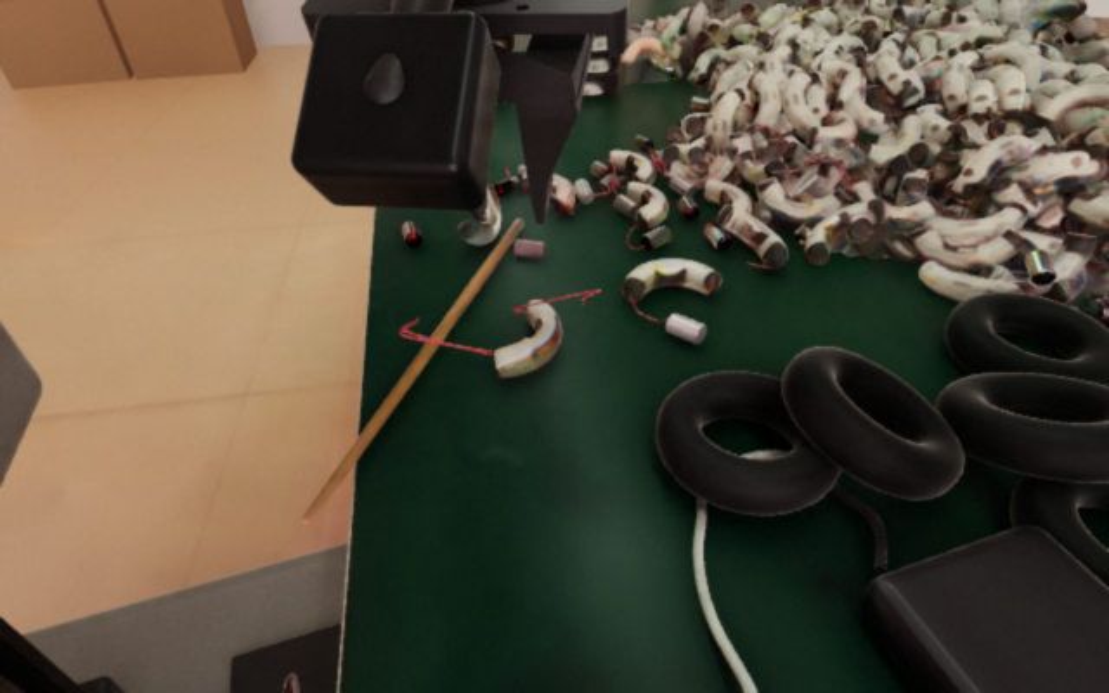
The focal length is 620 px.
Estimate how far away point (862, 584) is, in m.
0.215
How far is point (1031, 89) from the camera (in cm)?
46.1
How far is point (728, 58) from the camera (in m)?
0.596
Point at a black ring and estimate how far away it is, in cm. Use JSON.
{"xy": [683, 411], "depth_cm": 25.0}
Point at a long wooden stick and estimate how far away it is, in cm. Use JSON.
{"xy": [402, 387], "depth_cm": 29.0}
